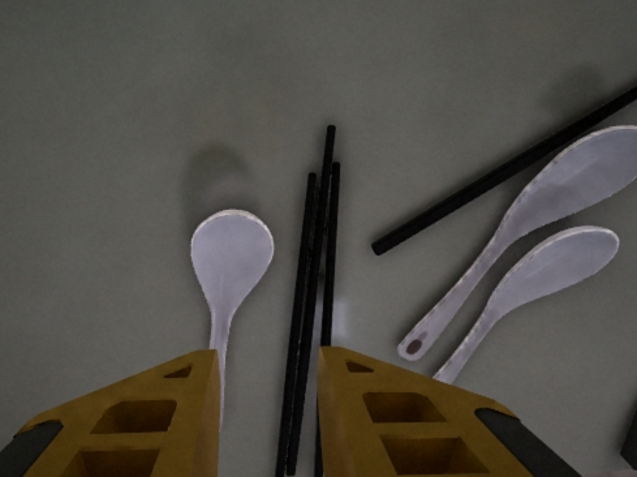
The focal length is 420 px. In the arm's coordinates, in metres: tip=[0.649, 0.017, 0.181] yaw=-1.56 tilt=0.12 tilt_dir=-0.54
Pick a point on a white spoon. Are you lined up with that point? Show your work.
White spoon: at (567, 173)
Where the gripper would land: (246, 185)
Offset right in the image: about 0.163 m
Offset up in the image: about 0.004 m
Image right, in the arm's axes = (cos(yaw), sin(yaw)) = (cos(-1.56), sin(-1.56)) = (0.011, -1.000)
Image up, in the arm's axes = (-sin(yaw), cos(yaw)) = (1.000, 0.011)
Move = offset right * image right + offset up * image up = 0.163 * (0.011, -1.000) + 0.004 * (1.000, 0.011) = (0.006, -0.163) m
Target = tip + move = (0.649, 0.017) + (0.006, -0.163) = (0.655, -0.146) m
Distance to move = sqrt(0.006^2 + (-0.163)^2) = 0.163 m
Lined up (within 0.02 m)? 0.163 >= 0.02, so no
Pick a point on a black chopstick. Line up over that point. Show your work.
Black chopstick: at (327, 312)
Where the gripper would land: (246, 185)
Offset right in the image: about 0.044 m
Offset up in the image: about -0.074 m
Image right, in the arm's axes = (cos(yaw), sin(yaw)) = (cos(-1.56), sin(-1.56)) = (0.011, -1.000)
Image up, in the arm's axes = (-sin(yaw), cos(yaw)) = (1.000, 0.011)
Move = offset right * image right + offset up * image up = 0.044 * (0.011, -1.000) + (-0.074) * (1.000, 0.011) = (-0.074, -0.045) m
Target = tip + move = (0.649, 0.017) + (-0.074, -0.045) = (0.575, -0.028) m
Distance to move = sqrt((-0.074)^2 + (-0.045)^2) = 0.087 m
Lined up already (within 0.02 m)? 0.087 >= 0.02, so no
